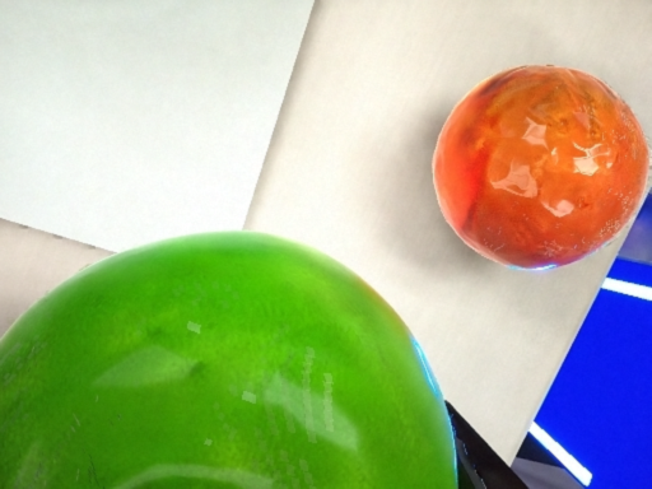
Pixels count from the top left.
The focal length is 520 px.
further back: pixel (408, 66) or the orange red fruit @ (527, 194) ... pixel (408, 66)
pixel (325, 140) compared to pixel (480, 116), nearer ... pixel (480, 116)
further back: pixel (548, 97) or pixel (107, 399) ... pixel (548, 97)
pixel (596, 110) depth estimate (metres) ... 0.168
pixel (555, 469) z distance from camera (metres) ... 1.092
